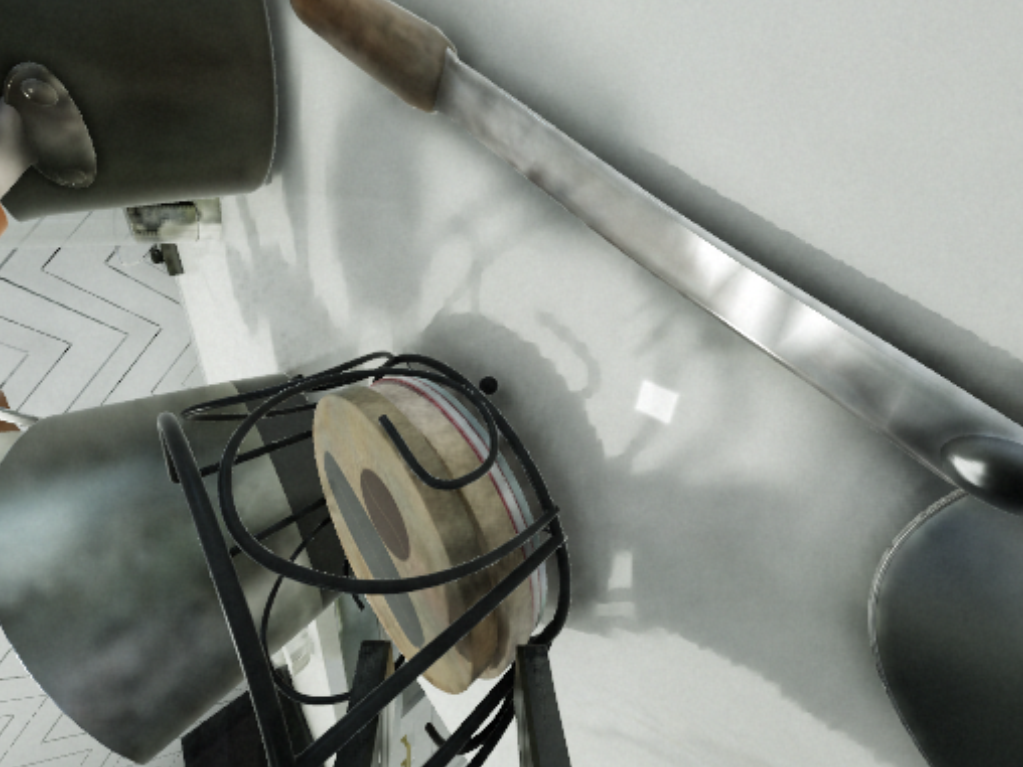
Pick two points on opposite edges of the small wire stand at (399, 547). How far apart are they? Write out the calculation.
Real span: about 7.6 cm
Edges: (221, 609), (549, 496)
Apparent span = sqrt((549 - 221)^2 + (609 - 496)^2) = 347 px
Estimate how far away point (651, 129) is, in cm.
7.2
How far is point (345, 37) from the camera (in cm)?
12.2
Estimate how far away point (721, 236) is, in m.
0.07
